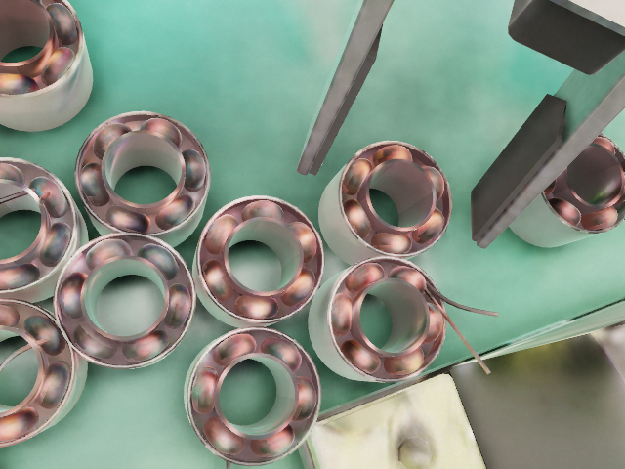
what's the real distance the stator @ (422,187) to the point at (562,15)
Report lengths in inches. The distance is about 4.4 inches.
Give the 3D distance separating the point at (574,178) and the point at (421,40). Report lengths in inches. They're about 3.7 inches apart.
between the point at (562,15) and the point at (283,65) which is further from camera The point at (283,65) is further away.
the camera and the point at (574,178) more than 30 inches apart? no
How far away does the stator @ (422,187) sit from the point where this was shot in inches? Roughly 9.5 inches.
Guess how far the point at (432,241) is from the lens. Report lengths in inches. Roughly 9.3 inches.
Of the two, the point at (103,256) and the point at (421,40), which one is farther back? The point at (421,40) is the more distant one.
